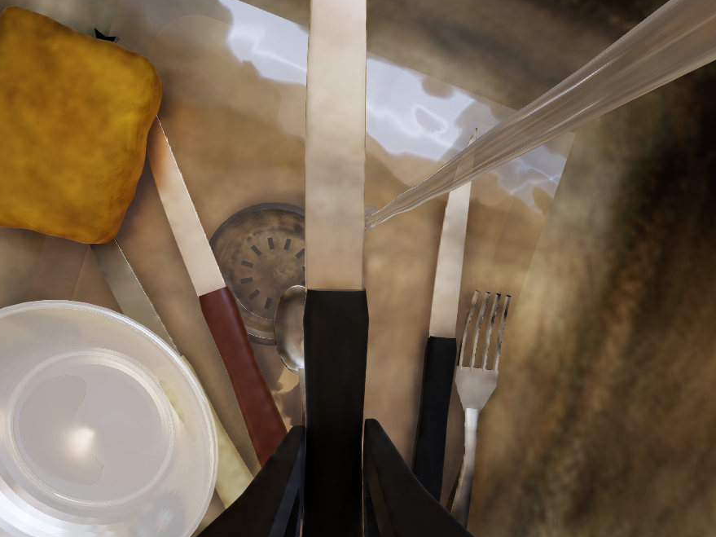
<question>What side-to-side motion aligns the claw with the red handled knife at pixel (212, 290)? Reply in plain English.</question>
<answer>Looks like 6.0 centimetres to the left.</answer>
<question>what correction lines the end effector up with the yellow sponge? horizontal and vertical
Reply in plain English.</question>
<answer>Slide 11.2 centimetres to the left and 8.5 centimetres up.</answer>
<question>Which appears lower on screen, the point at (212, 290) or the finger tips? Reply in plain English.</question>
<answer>In the image, the finger tips appear lower than the point at (212, 290).</answer>
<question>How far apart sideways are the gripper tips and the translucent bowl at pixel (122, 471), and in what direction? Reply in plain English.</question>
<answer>I'd say 10.6 centimetres to the left.</answer>
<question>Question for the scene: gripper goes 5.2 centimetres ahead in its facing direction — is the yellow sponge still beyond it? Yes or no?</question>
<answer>Yes</answer>
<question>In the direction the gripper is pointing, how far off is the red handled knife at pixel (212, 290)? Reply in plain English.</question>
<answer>I'd say 9.4 centimetres.</answer>
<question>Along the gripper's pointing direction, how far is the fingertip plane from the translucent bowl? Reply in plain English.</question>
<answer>6.5 centimetres or so.</answer>
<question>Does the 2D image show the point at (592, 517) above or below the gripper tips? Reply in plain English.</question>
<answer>In the 2D image, the point at (592, 517) is below the gripper tips.</answer>
